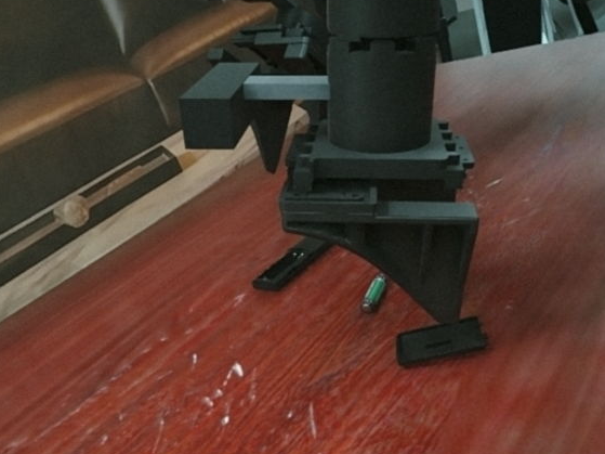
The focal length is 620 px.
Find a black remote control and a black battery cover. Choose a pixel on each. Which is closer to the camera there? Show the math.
Black remote control: pixel (314, 246), depth: about 58.9 cm
Black battery cover: pixel (463, 334), depth: about 41.1 cm
Comparison: 41.1 < 58.9
Closer to the camera: black battery cover
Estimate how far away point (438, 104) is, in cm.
92.9
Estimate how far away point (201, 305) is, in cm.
58.8
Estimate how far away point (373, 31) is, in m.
0.29
